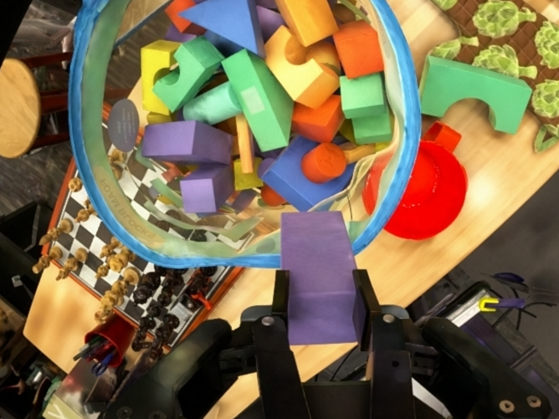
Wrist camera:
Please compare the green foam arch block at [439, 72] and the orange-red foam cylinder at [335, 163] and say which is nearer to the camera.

the orange-red foam cylinder

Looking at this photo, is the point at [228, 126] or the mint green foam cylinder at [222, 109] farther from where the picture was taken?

the point at [228, 126]

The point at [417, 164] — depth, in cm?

53.0 cm

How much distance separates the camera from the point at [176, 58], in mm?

337 mm

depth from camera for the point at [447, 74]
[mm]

431 mm

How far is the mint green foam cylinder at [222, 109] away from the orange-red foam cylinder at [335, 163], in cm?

12.6 cm

